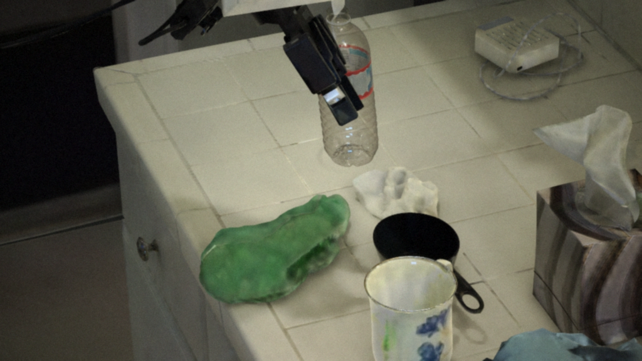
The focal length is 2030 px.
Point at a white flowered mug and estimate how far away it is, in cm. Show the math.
Location: (399, 316)
Edge pixels: (370, 308), (452, 308)
Size in the image = 452 − 370 = 82 px
True size ≈ 7.8 cm
Depth = focal length × true size ÷ size in the image = 2030 × 7.8 ÷ 82 = 193.1 cm
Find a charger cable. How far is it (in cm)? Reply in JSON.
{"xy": [487, 86], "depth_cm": 245.3}
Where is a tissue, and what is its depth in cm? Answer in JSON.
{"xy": [599, 192], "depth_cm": 198.2}
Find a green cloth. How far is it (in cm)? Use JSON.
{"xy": [264, 273], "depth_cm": 209.4}
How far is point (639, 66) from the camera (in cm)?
248.4
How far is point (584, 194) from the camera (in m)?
2.002
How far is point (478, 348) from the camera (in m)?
2.025
